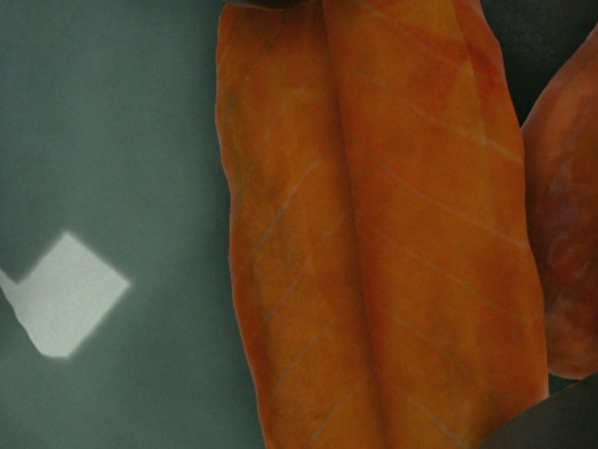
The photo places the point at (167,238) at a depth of fourteen centimetres.
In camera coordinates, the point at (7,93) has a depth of fourteen centimetres.
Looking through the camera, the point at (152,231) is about fourteen centimetres away.
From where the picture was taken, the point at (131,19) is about fourteen centimetres away.
